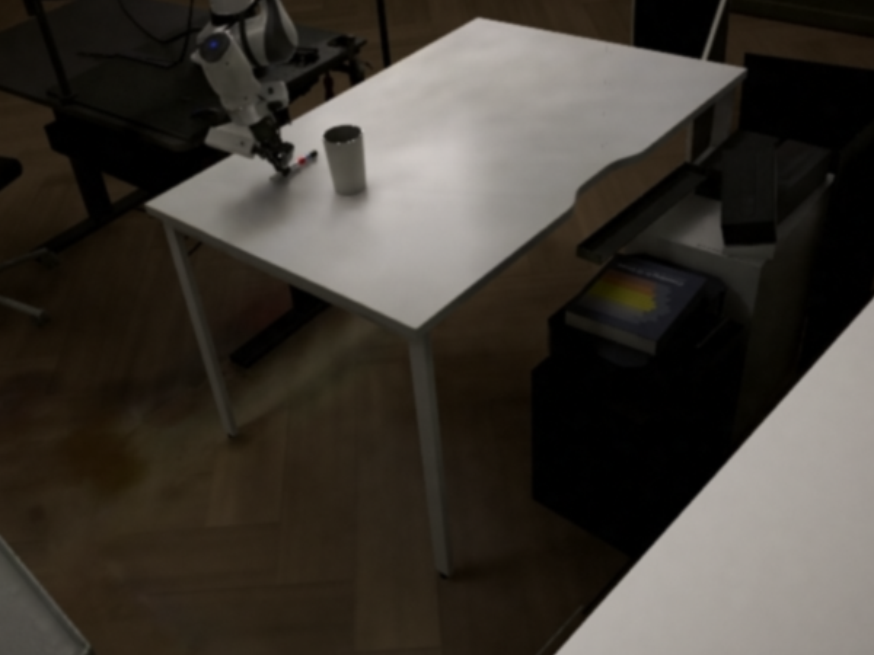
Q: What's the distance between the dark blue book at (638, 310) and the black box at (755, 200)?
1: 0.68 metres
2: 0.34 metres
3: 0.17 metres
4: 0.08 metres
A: 2
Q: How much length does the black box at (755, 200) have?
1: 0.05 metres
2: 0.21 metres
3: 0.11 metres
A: 2
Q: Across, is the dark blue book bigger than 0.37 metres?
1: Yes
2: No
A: 2
